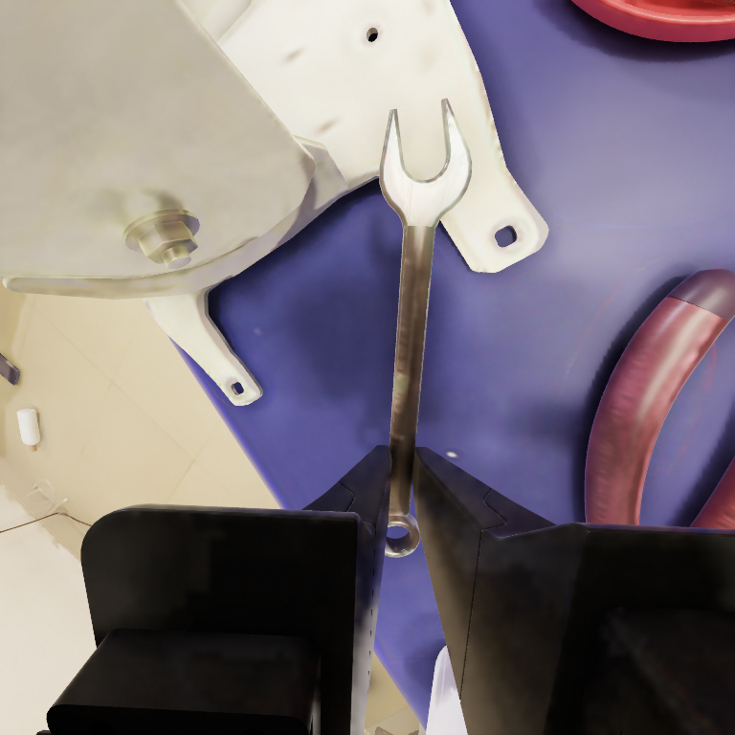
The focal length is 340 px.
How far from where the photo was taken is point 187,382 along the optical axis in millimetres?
1105

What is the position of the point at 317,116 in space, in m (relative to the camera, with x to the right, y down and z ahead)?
(-0.018, -0.088, 0.117)

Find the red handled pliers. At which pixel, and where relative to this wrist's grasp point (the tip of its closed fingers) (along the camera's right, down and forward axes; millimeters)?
(656, 350), offset (84, -36, 1)

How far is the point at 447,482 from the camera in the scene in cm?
7.5

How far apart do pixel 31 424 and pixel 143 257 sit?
1.78 m

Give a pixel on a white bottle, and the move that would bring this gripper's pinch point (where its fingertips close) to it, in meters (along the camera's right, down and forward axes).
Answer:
(30,421), offset (-1.329, 0.181, 1.205)

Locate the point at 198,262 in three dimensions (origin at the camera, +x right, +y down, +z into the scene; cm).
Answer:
(-5.4, -3.4, 10.8)

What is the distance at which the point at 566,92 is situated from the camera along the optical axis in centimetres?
11.2

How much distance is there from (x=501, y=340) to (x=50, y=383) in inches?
67.86

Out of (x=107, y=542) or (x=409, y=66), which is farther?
(x=409, y=66)

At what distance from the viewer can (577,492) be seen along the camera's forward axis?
0.14 meters

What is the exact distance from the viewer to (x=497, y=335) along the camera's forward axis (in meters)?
0.14

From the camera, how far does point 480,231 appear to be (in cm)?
12.6

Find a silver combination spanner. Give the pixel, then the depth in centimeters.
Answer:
[417, 247], 8.4 centimeters

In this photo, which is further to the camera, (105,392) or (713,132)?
(105,392)

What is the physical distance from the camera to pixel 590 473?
12.9cm

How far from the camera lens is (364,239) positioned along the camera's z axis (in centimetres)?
14.1

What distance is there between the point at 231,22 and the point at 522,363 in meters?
0.17

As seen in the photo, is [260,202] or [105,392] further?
[105,392]

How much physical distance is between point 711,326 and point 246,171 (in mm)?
139
